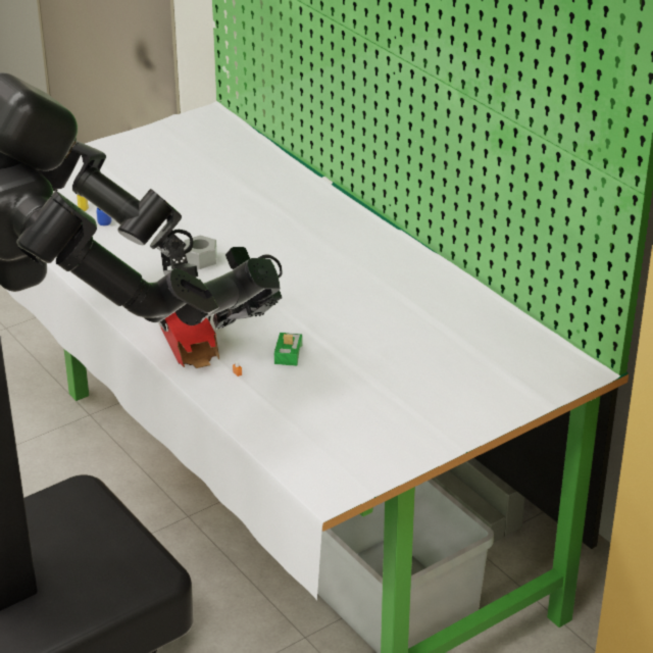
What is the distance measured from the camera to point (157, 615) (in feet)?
12.97

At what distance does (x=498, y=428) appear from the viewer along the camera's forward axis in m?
3.58

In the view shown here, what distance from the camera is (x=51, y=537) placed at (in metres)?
4.13

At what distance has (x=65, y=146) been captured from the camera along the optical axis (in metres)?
3.34

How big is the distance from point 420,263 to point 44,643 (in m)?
1.38

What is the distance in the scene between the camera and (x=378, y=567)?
441.0cm

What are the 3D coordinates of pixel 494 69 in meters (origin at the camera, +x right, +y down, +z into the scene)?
(0.404, -0.617, 3.738)

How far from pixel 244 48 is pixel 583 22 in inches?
59.12

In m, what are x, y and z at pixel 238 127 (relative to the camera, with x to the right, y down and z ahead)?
(-0.272, -0.616, 4.800)

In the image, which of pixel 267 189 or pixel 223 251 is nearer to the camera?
pixel 223 251

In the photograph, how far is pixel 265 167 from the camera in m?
4.59

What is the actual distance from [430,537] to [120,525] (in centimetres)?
86.0

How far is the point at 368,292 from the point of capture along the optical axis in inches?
159.15

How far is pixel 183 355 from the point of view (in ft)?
12.49

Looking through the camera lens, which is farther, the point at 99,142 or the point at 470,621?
the point at 99,142

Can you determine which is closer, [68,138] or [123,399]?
[68,138]

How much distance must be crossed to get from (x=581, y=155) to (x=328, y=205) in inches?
39.76
